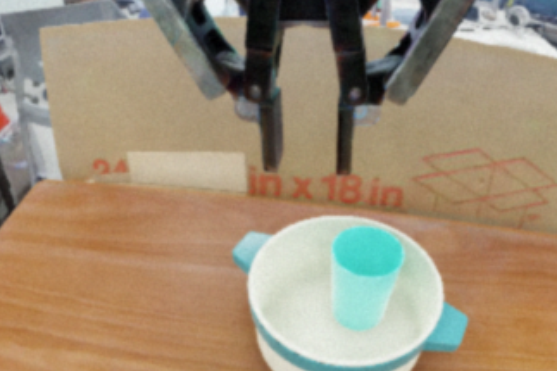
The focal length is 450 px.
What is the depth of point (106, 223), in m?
0.397
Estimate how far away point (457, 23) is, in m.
0.153
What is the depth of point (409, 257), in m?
0.320
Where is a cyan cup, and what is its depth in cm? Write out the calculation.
Location: (366, 273)
Opposite edges: (368, 226), (368, 329)
Apparent span = 329 − 226 = 103 px
Actual span ≈ 7.3 cm
Distance = focal length × actual span ÷ apparent span = 450 × 7.3 ÷ 103 = 31.9 cm
